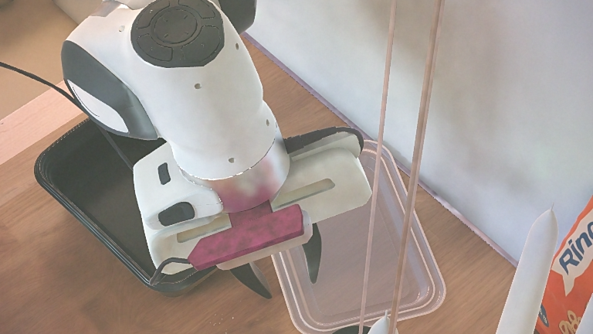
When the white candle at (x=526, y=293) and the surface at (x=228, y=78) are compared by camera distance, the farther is the surface at (x=228, y=78).
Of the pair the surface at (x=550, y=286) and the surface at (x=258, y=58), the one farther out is the surface at (x=258, y=58).
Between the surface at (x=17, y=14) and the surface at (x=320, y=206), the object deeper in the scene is the surface at (x=17, y=14).
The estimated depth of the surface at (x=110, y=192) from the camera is 122 cm.
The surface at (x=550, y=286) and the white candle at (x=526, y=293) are 41 cm apart.
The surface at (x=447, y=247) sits 119 cm from the camera.
